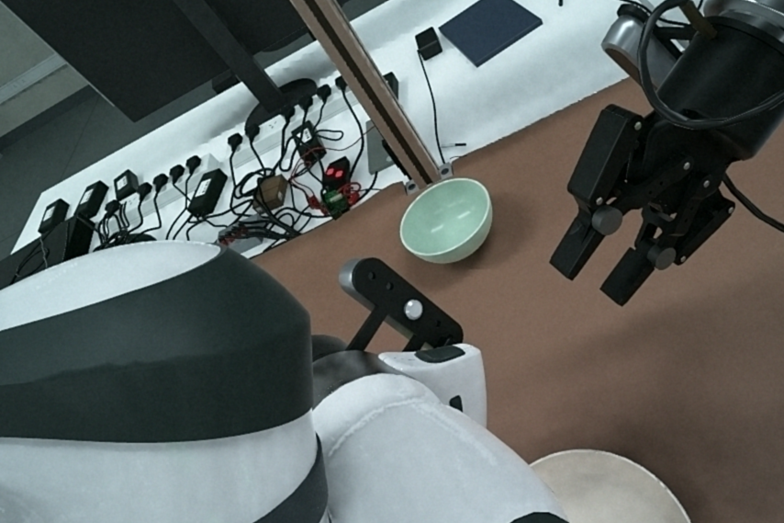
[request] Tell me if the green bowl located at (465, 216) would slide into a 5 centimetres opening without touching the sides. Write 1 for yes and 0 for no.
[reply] 0
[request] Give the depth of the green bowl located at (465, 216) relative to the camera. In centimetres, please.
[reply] 81.9 centimetres.
